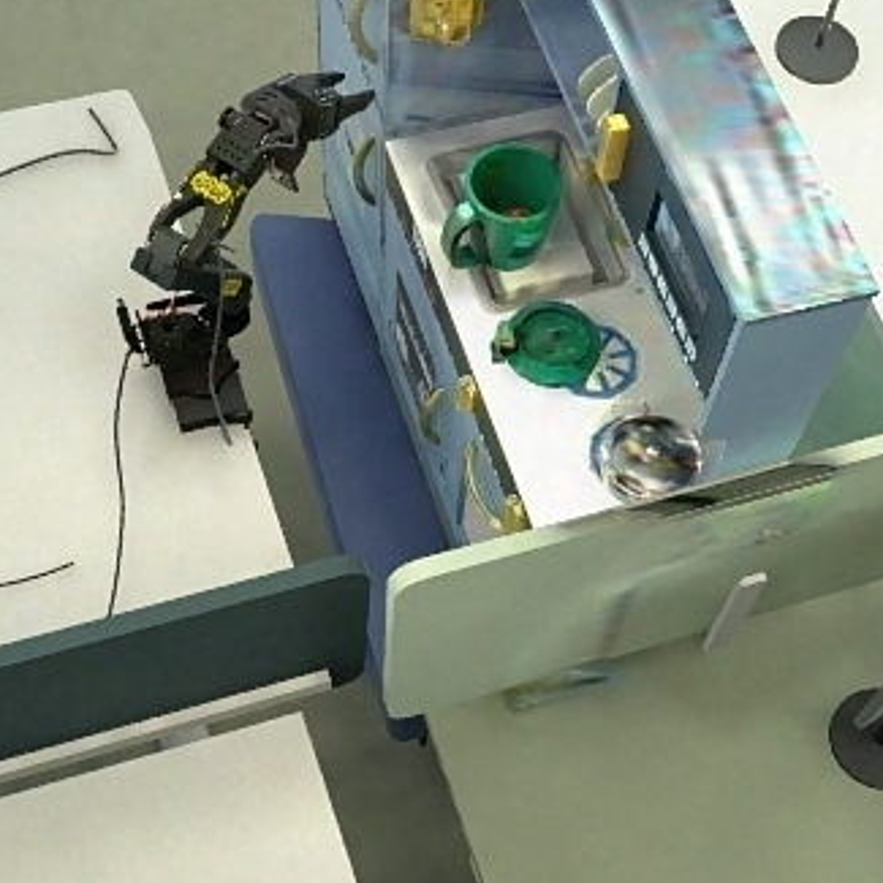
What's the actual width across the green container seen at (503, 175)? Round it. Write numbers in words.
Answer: ten centimetres
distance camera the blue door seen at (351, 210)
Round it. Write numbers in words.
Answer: one hundred ninety-six centimetres
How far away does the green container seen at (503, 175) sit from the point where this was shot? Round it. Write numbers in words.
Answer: one hundred fifty-eight centimetres
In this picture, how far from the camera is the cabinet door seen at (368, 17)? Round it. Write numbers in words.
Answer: one hundred fifty-seven centimetres
